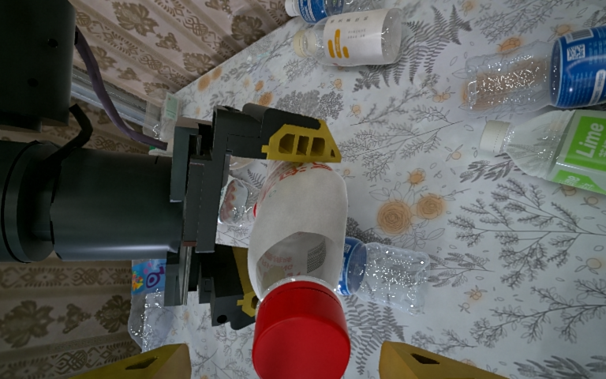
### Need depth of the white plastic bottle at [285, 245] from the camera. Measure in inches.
4.4

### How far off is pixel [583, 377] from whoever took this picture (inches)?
9.2

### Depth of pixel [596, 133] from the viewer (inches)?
8.6

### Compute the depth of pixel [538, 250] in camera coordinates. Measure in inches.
10.5

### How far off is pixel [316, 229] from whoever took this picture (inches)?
4.6

